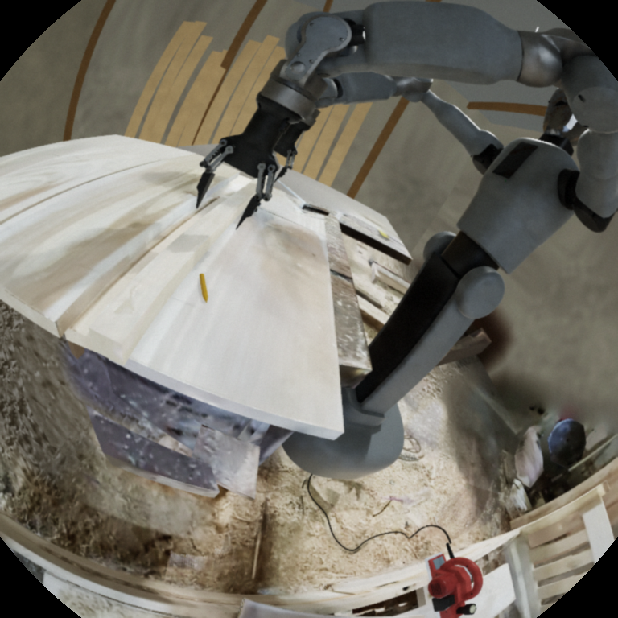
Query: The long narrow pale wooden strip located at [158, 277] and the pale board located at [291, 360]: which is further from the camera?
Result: the pale board
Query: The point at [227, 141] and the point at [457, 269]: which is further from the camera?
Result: the point at [457, 269]
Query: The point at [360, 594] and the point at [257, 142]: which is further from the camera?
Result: the point at [360, 594]
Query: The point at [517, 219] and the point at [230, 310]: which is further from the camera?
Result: the point at [517, 219]
